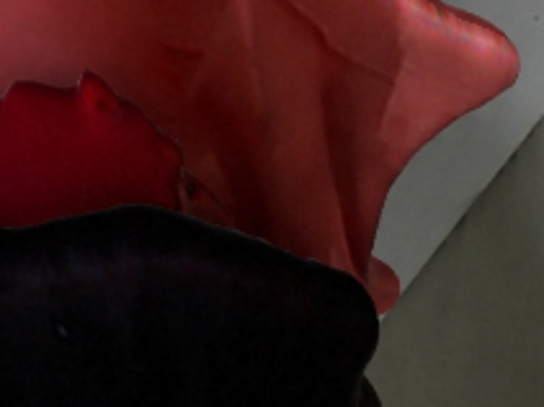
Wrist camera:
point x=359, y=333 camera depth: 0.17 m
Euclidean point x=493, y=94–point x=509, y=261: 0.13 m
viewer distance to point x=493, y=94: 0.18 m
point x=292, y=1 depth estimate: 0.16 m
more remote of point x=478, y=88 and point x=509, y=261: point x=509, y=261
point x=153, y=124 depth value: 0.16 m
